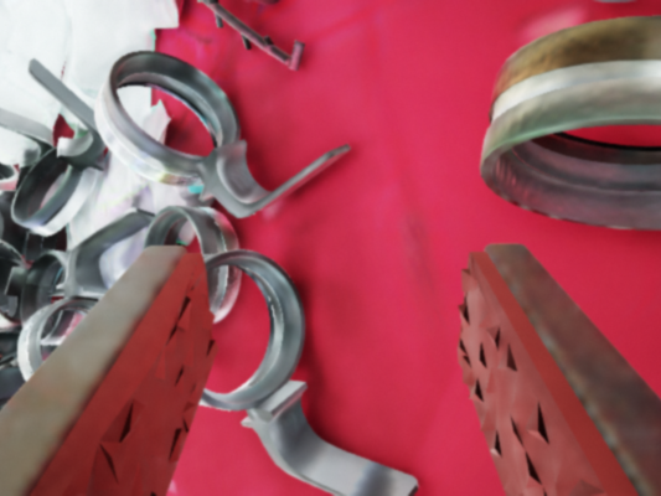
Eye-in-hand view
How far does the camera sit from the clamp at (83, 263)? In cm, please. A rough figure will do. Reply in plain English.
I'd estimate 38 cm.

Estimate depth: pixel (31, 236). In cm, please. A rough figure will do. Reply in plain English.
Looks like 46 cm.

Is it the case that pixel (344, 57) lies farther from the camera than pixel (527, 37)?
Yes.

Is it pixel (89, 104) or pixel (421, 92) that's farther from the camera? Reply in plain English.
Pixel (89, 104), it's more distant.

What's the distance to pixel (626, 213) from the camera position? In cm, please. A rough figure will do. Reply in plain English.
Approximately 16 cm.

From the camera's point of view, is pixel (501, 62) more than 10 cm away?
Yes.

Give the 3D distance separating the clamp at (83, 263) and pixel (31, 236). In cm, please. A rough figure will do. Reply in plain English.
They're about 12 cm apart.

